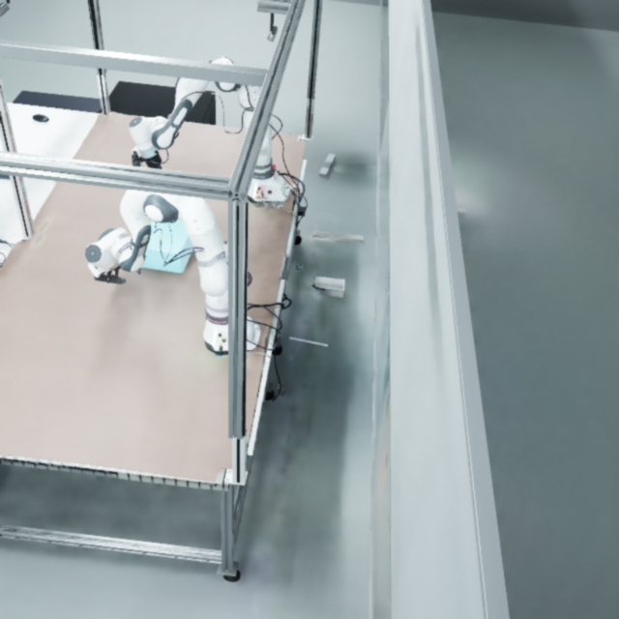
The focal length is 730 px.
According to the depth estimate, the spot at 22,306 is 9.7 ft from the camera.
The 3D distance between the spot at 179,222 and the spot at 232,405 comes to 4.6 ft.
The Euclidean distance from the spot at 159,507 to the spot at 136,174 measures 6.4 ft.
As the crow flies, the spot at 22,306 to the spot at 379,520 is 5.5 ft.
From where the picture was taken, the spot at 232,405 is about 7.0 ft away.
